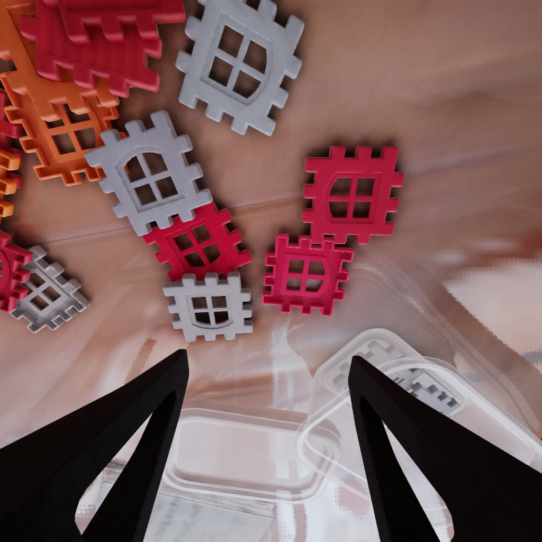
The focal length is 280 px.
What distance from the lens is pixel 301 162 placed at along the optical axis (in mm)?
154

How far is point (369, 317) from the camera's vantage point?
196 millimetres

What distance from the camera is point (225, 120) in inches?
5.71

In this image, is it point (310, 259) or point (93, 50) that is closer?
point (93, 50)

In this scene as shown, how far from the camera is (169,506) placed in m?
0.28

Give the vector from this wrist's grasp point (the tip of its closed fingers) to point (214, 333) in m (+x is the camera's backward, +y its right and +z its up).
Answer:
(-0.080, -0.039, -0.005)

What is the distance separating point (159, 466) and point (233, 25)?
179mm

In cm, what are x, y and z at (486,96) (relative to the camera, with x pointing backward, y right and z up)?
(-14.0, 11.0, 8.9)

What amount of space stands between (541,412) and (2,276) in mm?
422

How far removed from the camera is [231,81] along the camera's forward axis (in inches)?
5.25

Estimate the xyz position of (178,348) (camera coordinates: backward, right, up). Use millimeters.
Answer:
(-208, -70, -58)

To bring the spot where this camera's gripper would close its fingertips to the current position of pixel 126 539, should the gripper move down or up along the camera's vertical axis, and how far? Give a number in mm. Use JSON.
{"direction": "down", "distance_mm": 34}

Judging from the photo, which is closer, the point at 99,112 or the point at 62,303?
the point at 99,112

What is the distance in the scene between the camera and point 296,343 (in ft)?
0.68

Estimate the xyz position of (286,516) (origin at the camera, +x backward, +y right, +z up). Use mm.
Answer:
(-306, 17, -273)

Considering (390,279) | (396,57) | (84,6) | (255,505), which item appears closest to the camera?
(84,6)

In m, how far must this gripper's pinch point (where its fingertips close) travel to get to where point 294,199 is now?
0.10

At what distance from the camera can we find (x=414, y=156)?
0.15 meters

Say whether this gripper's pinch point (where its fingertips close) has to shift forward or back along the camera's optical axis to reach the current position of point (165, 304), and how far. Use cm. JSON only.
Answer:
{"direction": "forward", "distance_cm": 7.9}

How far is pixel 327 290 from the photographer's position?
184mm

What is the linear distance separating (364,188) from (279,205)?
0.05 metres

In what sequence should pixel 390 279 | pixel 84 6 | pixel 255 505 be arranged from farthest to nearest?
1. pixel 255 505
2. pixel 390 279
3. pixel 84 6

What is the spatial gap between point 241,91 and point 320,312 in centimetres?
13.9

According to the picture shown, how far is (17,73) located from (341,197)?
16.2 cm

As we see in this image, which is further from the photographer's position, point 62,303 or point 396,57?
point 62,303

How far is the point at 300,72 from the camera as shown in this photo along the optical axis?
13.6cm

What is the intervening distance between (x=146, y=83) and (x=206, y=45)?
32 mm
